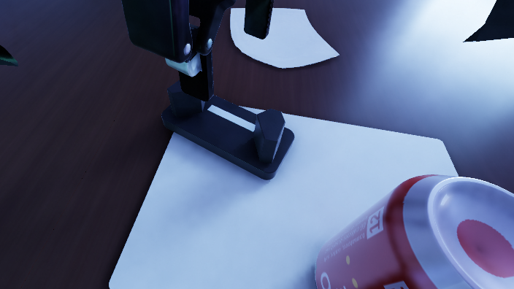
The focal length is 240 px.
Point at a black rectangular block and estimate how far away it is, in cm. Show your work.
Location: (239, 132)
Opposite edges: (167, 89), (287, 154)
Span in pixels = √((287 − 167)² + (154 − 89)²) = 136 px
Real span ≈ 13.2 cm
Depth = focal length × real span ÷ span in pixels = 240 × 13.2 ÷ 136 = 23.3 cm
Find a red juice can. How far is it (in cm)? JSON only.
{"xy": [415, 268], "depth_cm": 8.6}
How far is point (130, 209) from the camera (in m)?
0.216
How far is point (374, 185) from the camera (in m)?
0.236
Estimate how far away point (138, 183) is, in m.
0.231
